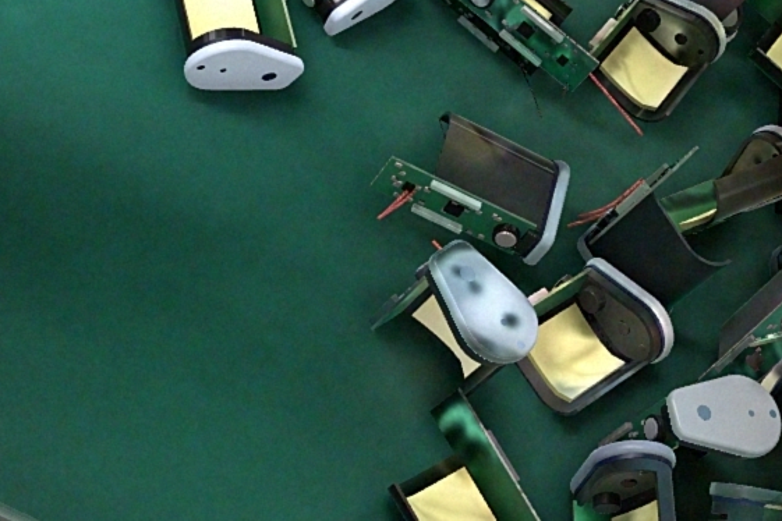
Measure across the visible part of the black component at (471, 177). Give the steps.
Actual size ≈ 3.2 cm
Edges: (456, 232), (486, 129)
Apparent size = sqrt((486 - 456)^2 + (232 - 129)^2) = 107 px
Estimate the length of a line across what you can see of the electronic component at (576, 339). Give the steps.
Actual size ≈ 4.5 cm
Edges: (521, 374), (649, 294)
Apparent size = sqrt((649 - 521)^2 + (374 - 294)^2) = 151 px
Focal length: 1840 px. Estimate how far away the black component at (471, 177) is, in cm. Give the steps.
Distance = focal length * actual size / apparent size = 1840 * 3.2 / 107 = 55.0 cm
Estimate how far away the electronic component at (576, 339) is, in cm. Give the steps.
Distance = focal length * actual size / apparent size = 1840 * 4.5 / 151 = 54.8 cm
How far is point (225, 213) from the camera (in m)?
0.51
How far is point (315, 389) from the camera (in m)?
0.50
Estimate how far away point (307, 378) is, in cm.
50.0
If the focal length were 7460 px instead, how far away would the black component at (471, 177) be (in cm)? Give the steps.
Distance = focal length * actual size / apparent size = 7460 * 3.2 / 107 = 223.1 cm
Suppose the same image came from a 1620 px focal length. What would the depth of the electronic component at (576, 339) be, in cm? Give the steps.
Distance = focal length * actual size / apparent size = 1620 * 4.5 / 151 = 48.3 cm
